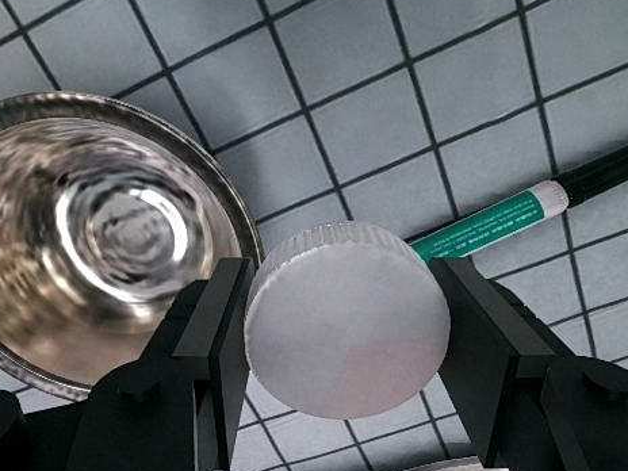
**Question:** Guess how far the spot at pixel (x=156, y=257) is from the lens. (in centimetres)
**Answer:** 20.0 cm

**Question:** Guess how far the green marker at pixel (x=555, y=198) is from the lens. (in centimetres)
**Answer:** 18.0 cm

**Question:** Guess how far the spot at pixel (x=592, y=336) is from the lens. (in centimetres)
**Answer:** 22.3 cm

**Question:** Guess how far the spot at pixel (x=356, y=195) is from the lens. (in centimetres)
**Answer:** 19.4 cm

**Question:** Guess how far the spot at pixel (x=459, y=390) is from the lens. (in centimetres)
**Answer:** 7.5 cm

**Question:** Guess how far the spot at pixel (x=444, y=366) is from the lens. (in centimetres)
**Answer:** 8.2 cm

